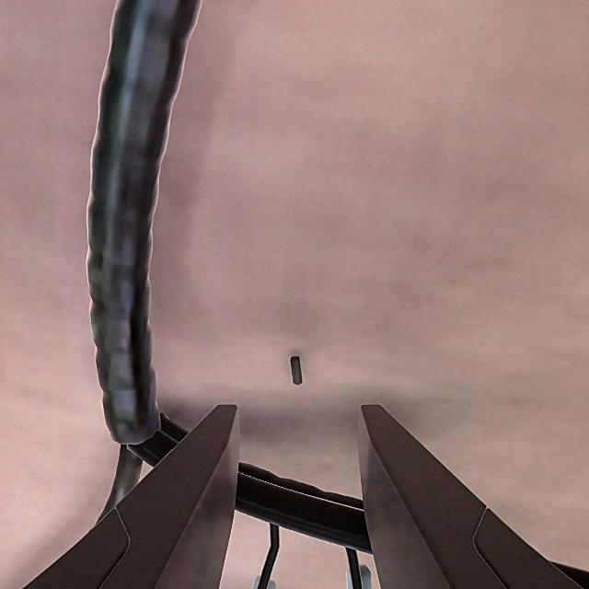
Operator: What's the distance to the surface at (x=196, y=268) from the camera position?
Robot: Around 4.4 inches.
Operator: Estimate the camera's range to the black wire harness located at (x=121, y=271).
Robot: Around 3.8 inches.
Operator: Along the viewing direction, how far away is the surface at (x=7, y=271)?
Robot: Around 4.4 inches.
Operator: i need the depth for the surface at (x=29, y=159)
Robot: Around 4.0 inches.
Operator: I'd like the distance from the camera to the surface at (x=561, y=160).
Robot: Around 3.9 inches.
